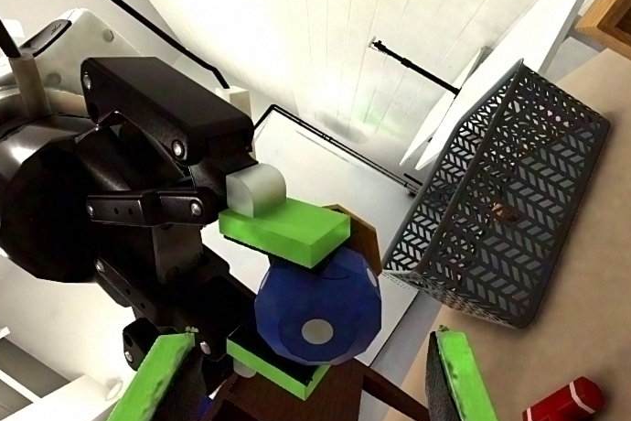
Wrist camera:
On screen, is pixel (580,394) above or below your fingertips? below
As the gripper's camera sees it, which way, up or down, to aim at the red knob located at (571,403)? down
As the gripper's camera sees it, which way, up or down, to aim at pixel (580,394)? down
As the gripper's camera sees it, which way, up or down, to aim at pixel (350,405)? down
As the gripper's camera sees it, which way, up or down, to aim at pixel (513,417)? down
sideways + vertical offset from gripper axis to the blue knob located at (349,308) 8 millimetres right, then 7 millimetres up
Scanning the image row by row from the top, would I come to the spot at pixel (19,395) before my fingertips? no
